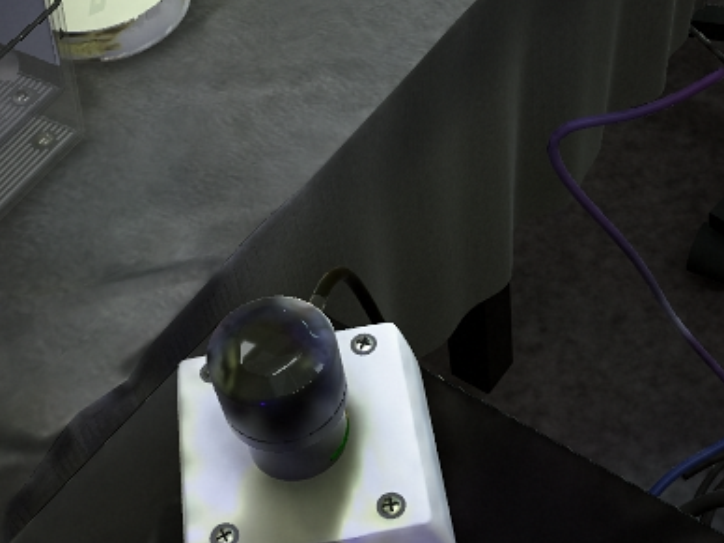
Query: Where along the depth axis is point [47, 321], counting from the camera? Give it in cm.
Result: About 47.1 cm.
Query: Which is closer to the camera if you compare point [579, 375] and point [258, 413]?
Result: Point [258, 413].
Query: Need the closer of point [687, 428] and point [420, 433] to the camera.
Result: Point [420, 433].
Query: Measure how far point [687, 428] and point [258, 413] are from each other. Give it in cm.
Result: About 97.9 cm.
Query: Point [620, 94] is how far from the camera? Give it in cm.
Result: About 82.7 cm.
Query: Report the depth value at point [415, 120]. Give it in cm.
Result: About 56.6 cm.
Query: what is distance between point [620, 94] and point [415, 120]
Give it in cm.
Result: About 30.7 cm.
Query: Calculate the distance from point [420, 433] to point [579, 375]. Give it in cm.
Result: About 93.9 cm.
